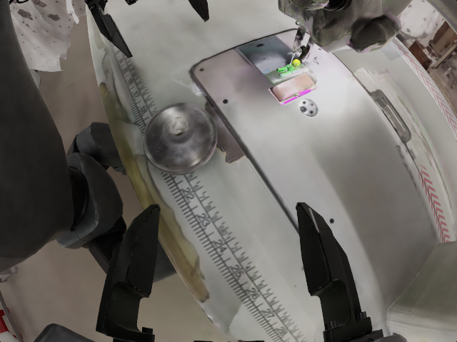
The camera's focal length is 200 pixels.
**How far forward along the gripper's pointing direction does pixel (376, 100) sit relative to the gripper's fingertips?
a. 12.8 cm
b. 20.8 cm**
a

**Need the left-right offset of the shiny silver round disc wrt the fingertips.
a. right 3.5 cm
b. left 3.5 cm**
b

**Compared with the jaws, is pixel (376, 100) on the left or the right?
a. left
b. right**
b

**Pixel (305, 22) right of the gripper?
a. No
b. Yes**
b

